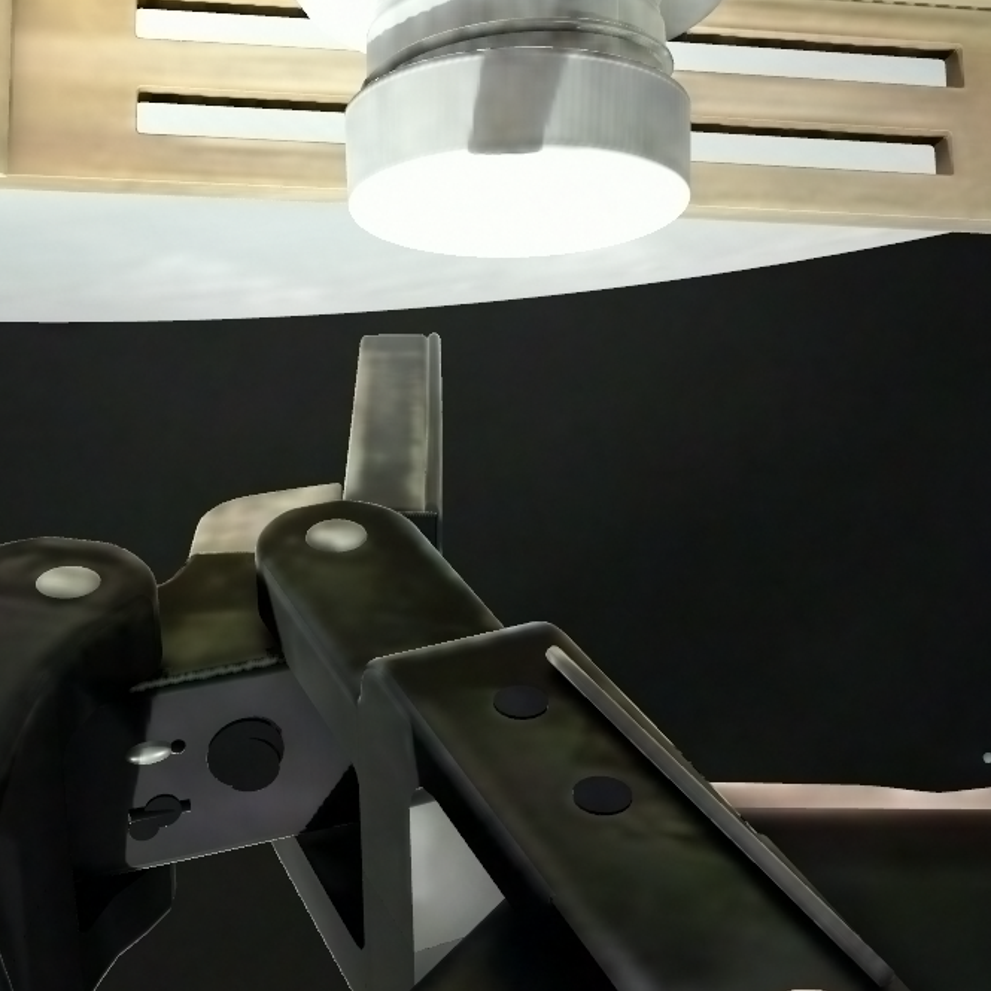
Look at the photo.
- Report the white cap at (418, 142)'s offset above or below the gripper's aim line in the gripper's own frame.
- Up 19 millimeters.
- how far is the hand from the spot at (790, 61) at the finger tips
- 278 millimeters.
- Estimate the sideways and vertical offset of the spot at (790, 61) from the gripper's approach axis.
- Right 57 millimeters, down 32 millimeters.
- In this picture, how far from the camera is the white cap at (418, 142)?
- 191 millimeters.
